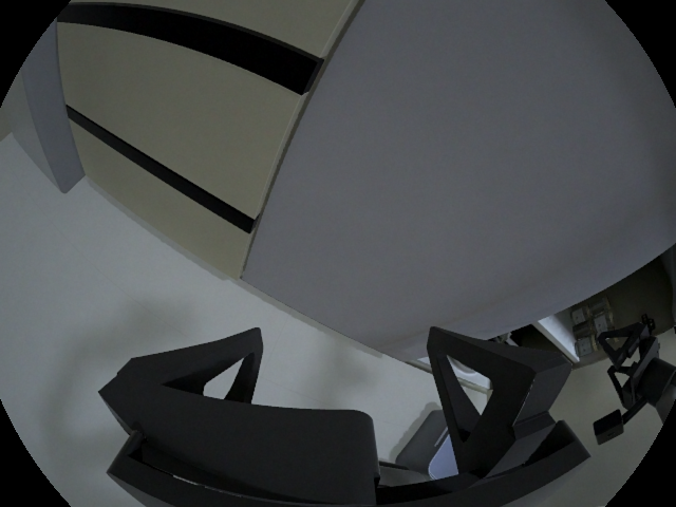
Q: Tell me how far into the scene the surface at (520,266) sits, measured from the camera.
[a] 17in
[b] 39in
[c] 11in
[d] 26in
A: [c] 11in
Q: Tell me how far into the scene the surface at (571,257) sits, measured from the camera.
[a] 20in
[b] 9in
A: [b] 9in
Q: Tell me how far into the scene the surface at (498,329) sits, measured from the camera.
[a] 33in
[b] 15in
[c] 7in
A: [b] 15in
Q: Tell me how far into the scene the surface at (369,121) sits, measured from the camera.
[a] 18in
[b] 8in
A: [b] 8in
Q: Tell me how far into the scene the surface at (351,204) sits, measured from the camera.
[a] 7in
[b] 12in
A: [b] 12in
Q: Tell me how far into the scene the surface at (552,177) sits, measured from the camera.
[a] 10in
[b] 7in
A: [b] 7in
